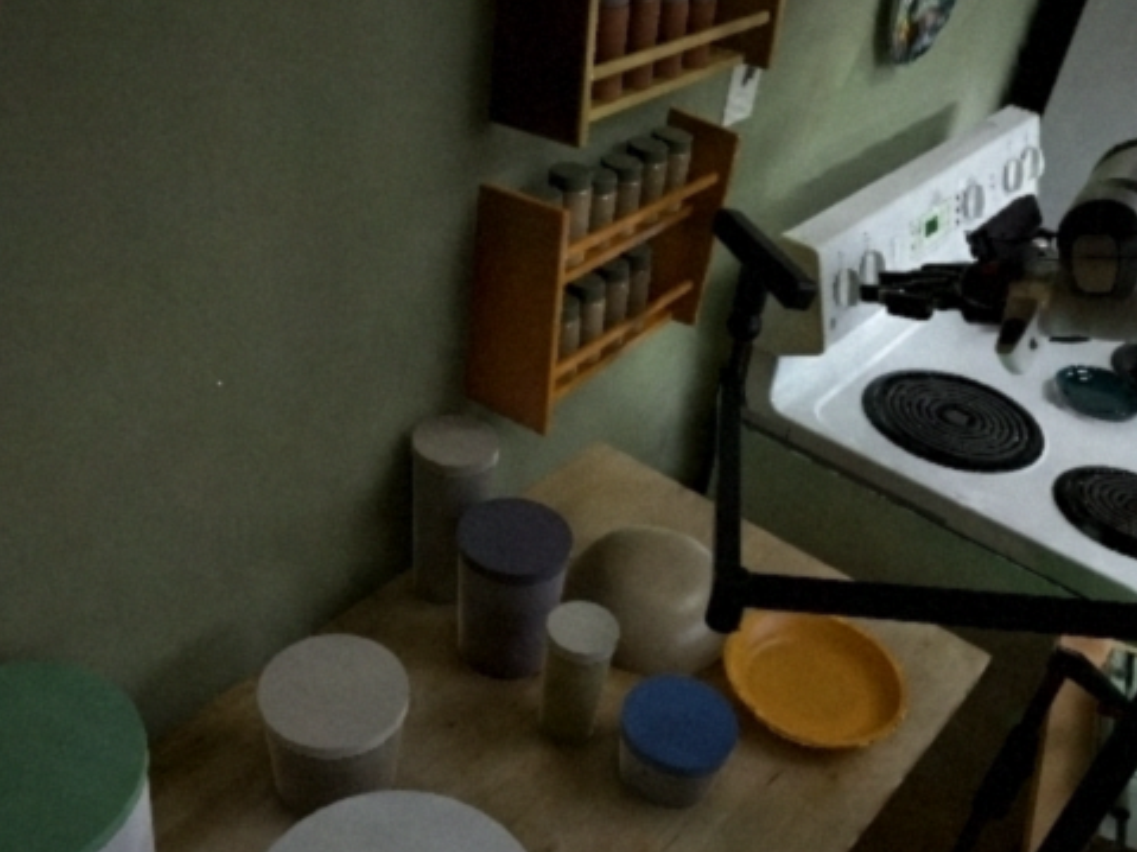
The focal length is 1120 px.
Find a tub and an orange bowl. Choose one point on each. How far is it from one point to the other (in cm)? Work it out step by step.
Tub: at (65, 841), depth ≈ 69.3 cm
Orange bowl: at (798, 675), depth ≈ 113.0 cm
Offset across the image ≈ 56.3 cm
Depth offset = 113.0 - 69.3 = 43.7 cm
Distance = √(offset across the image² + depth offset²) = √(56.3² + 43.7²) = 71.3 cm
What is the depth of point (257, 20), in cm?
73.1
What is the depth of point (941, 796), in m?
1.607
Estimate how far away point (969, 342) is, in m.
1.712
